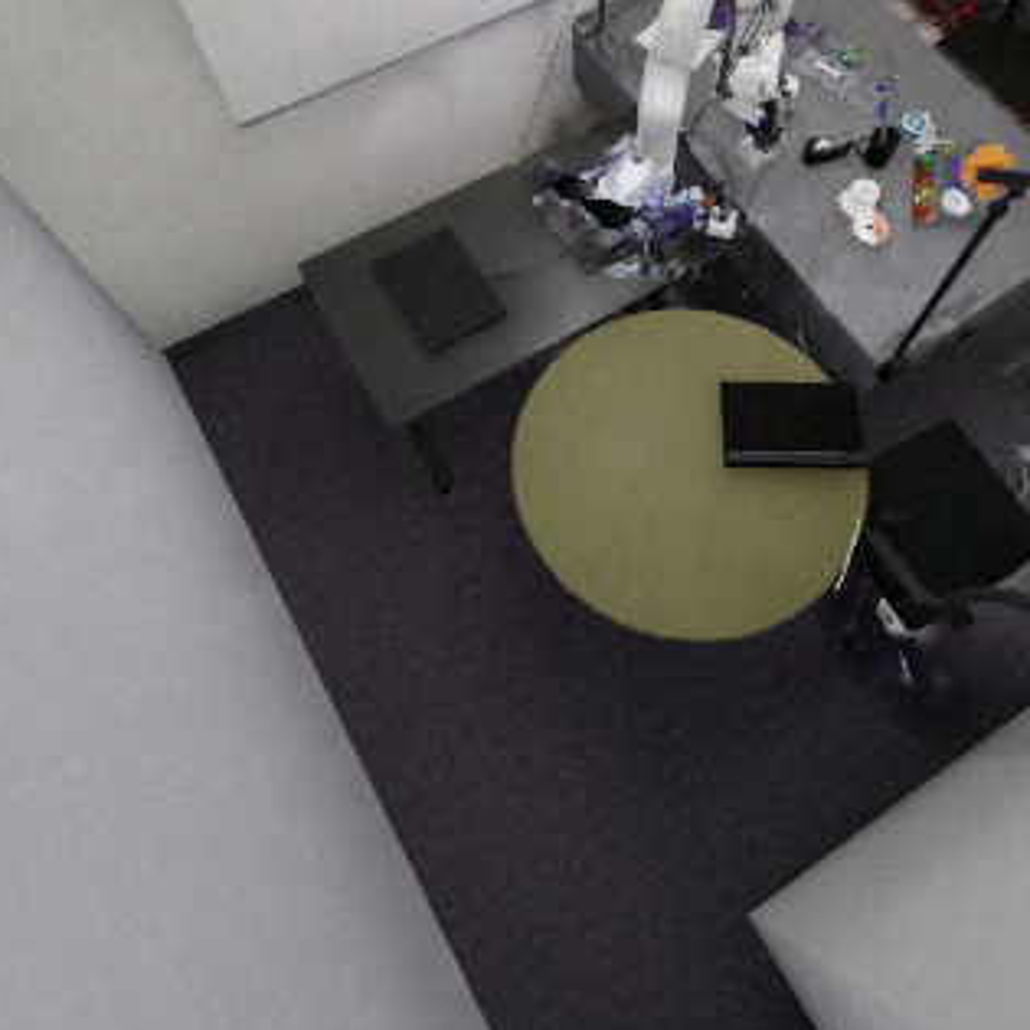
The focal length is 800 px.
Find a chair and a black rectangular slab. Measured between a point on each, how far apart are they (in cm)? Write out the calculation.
Chair: at (949, 518), depth ≈ 224.4 cm
Black rectangular slab: at (792, 443), depth ≈ 204.3 cm
Difference in the image plane ≈ 54.4 cm
Depth difference = 224.4 - 204.3 = 20.1 cm
Distance = √(difference in the image plane² + depth difference²) = √(54.4² + 20.1²) = 58.0 cm
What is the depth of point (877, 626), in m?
2.58
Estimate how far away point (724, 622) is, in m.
1.89
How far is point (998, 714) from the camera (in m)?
2.48
